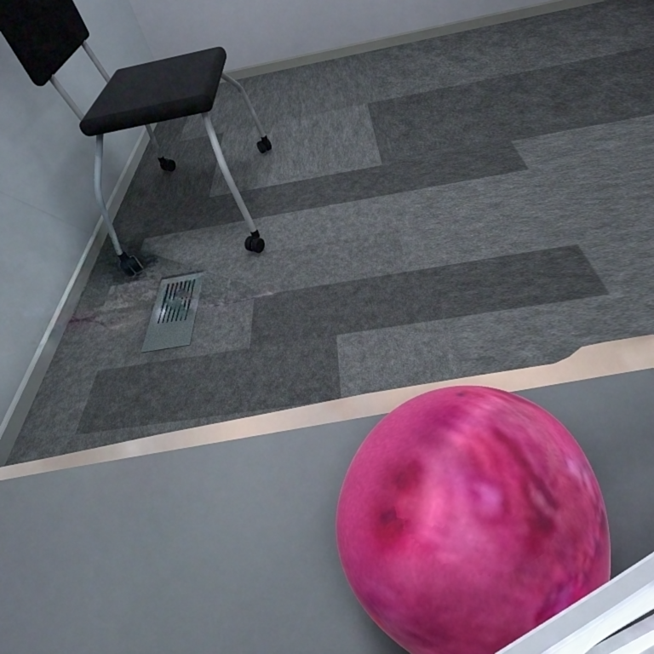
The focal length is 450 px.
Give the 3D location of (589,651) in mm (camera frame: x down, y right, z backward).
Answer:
(70, 57, -97)

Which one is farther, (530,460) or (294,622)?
(294,622)

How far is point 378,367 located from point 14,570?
1.019m

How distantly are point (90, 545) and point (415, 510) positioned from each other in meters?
0.147

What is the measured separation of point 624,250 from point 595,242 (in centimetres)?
7.8

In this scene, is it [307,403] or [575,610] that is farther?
[307,403]

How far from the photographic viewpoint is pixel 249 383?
3.973 feet

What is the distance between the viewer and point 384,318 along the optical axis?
127.4 centimetres

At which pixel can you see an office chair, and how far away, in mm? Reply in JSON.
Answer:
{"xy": [171, 97], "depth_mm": 1352}

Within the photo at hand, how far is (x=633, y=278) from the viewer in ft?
3.976

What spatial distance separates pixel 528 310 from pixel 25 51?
1.518 m

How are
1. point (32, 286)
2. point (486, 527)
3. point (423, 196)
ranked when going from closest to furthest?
point (486, 527) → point (32, 286) → point (423, 196)

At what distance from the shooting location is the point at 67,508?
0.656 ft

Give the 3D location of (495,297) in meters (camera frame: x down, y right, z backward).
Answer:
(-0.082, 0.467, -1.252)

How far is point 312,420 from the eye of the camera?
21.0cm

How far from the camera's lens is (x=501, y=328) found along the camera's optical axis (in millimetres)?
1182

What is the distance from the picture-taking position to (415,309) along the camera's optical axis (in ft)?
4.185

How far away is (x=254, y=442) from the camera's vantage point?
20.5cm
